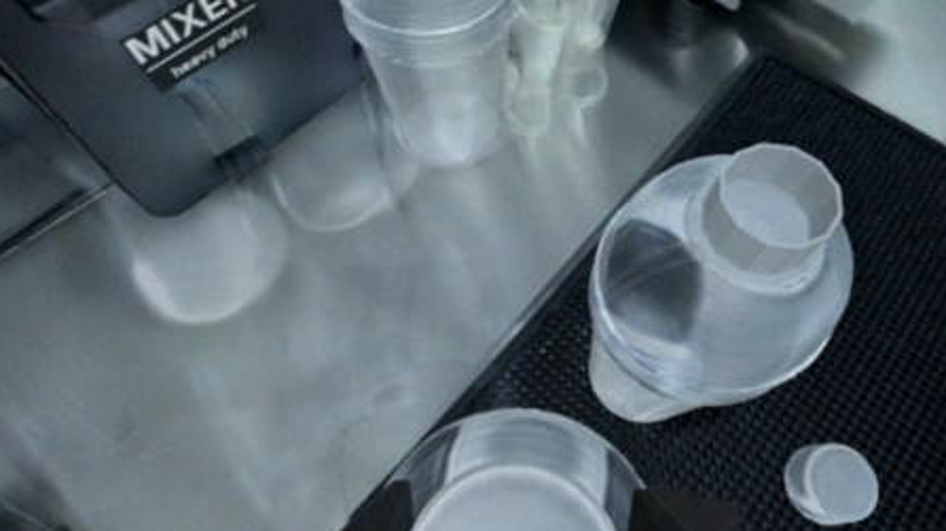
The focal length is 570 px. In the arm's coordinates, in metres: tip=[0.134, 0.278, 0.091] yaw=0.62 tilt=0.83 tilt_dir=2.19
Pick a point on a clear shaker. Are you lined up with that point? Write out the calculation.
Clear shaker: pixel (445, 22)
Spot straight below the gripper: (519, 516)
Gap right in the picture ≈ -0.045 m
Gap up in the picture ≈ 0.225 m
Picture right, in the arm's axes = (cos(yaw), sin(yaw)) = (cos(0.62), sin(0.62)) = (0.814, 0.581)
Picture up, in the arm's axes = (-sin(yaw), cos(yaw)) = (-0.581, 0.814)
Move = gap right × picture right + gap up × picture up = -0.045 × (0.814, 0.581) + 0.225 × (-0.581, 0.814) = (-0.167, 0.157) m
Target = tip + move = (0.134, 0.278) + (-0.167, 0.157) = (-0.033, 0.435) m
Distance to move = √((-0.167)² + 0.157²) = 0.229 m
Lined up (within 0.02 m)? 0.229 ≥ 0.02, so no
